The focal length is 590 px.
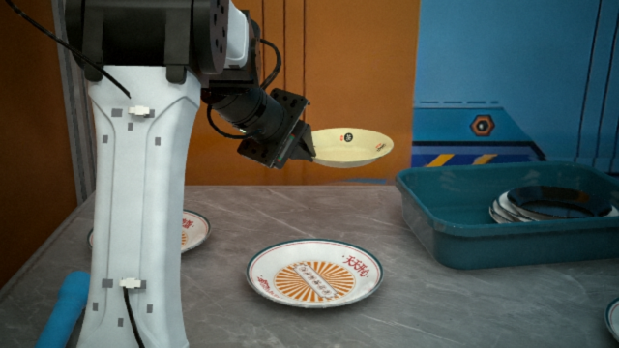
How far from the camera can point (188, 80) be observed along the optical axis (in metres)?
0.372

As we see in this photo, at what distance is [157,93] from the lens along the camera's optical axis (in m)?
0.362

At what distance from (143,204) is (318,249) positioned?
0.492m

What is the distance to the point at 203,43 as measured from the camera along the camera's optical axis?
14.39 inches

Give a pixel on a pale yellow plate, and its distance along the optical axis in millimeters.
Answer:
(354, 141), 928 millimeters

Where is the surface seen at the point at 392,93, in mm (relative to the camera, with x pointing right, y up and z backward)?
(153, 149, -1089)

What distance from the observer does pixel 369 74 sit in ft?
3.534

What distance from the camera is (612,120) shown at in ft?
3.650

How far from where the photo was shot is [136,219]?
0.356 metres

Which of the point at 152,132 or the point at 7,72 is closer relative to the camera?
the point at 152,132

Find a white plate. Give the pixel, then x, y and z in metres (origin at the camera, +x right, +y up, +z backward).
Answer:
(286,276), at (-0.030, -0.135, -0.771)

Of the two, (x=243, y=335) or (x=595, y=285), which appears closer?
(x=243, y=335)

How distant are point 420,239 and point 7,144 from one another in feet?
2.012

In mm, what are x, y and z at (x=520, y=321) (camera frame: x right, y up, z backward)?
(248, -173, -690)

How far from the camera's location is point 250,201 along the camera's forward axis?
1034 millimetres

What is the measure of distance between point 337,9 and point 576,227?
53.9 centimetres

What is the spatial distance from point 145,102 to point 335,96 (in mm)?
750

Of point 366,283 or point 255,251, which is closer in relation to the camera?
point 366,283

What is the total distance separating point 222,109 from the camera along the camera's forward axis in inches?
27.14
